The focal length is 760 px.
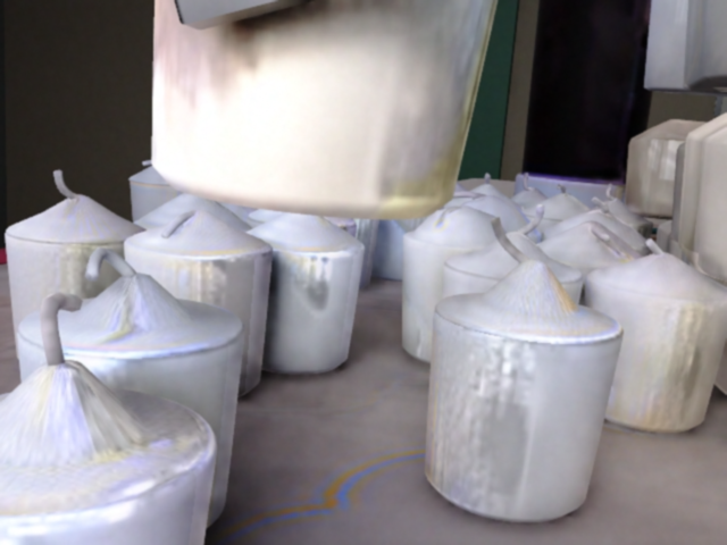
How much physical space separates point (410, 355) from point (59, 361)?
0.173 metres

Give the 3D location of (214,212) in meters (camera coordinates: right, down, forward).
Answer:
(-0.047, -0.019, 0.238)

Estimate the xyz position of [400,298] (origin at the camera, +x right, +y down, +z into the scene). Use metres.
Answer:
(0.016, 0.011, 0.339)

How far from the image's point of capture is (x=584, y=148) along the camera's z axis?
1.481 ft

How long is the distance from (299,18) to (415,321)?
18.3cm

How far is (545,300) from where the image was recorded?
149mm

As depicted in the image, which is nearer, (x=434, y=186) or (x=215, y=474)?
(x=434, y=186)

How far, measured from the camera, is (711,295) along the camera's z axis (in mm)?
193

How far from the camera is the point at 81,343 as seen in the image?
11.9 centimetres

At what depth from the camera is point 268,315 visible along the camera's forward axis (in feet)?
0.723

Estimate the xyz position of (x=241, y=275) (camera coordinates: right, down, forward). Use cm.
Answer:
(-3.1, 0.1, 19.2)

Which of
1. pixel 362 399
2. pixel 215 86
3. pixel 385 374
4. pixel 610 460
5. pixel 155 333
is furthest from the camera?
pixel 385 374

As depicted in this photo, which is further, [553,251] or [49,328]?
[553,251]

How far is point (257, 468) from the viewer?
16.5 centimetres

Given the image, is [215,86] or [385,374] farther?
[385,374]

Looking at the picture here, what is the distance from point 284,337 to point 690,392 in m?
0.111

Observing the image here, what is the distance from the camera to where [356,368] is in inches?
9.36

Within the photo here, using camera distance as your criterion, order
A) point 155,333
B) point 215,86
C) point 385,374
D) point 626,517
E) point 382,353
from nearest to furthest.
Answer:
point 215,86 < point 155,333 < point 626,517 < point 385,374 < point 382,353

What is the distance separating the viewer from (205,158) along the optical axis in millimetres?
73

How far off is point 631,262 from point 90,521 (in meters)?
0.168

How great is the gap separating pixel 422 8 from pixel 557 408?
3.66 inches

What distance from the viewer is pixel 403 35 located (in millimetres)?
69

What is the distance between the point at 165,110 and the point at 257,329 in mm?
130
